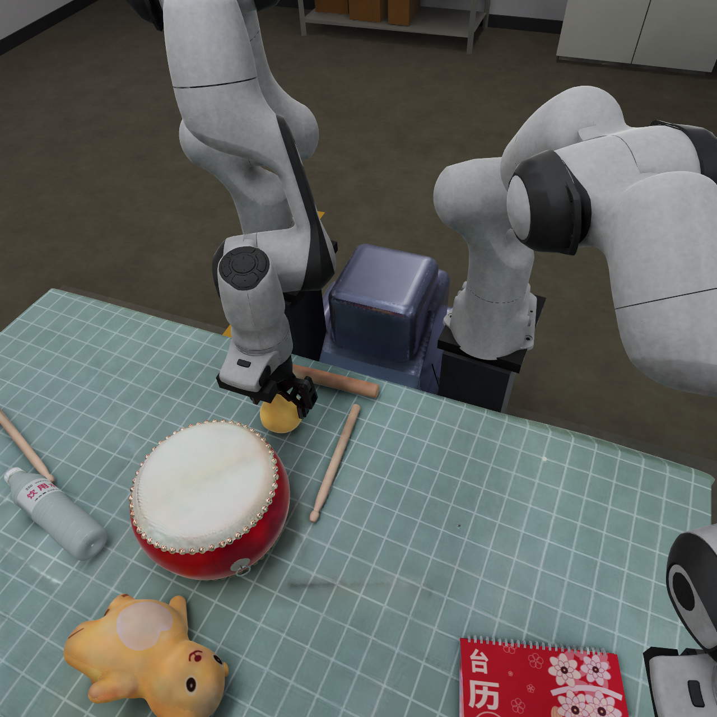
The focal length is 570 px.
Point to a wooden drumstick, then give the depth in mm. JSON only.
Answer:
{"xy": [23, 444], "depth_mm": 1050}

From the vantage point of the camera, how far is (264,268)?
773 mm

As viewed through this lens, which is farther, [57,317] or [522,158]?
[57,317]

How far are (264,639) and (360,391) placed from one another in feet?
1.486

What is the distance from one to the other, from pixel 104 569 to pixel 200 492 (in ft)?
0.761

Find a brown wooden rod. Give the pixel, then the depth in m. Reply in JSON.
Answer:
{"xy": [321, 378], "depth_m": 1.107}

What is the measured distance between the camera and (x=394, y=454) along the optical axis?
1020 mm

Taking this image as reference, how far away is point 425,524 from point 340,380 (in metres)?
0.315

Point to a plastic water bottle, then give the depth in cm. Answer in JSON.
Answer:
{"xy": [68, 521], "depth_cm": 90.1}

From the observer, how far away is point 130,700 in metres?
0.790

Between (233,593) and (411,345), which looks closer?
(233,593)

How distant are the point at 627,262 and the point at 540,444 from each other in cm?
57.5

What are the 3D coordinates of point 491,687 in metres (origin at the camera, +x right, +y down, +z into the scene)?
(0.178, 0.441, 0.771)

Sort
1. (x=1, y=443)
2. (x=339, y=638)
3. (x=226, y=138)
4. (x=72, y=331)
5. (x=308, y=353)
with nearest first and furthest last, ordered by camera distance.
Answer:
(x=226, y=138), (x=339, y=638), (x=1, y=443), (x=72, y=331), (x=308, y=353)

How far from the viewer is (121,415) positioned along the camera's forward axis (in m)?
1.099

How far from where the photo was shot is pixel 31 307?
1.309 meters

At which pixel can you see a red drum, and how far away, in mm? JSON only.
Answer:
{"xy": [218, 485], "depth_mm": 845}

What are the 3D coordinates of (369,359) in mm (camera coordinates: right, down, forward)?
(26, 3, 1359)

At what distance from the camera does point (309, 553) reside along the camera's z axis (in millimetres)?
909

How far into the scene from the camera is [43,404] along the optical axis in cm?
112.7

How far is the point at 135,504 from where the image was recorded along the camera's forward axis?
2.758ft

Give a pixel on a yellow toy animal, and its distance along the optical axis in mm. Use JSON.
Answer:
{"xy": [173, 685], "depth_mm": 715}
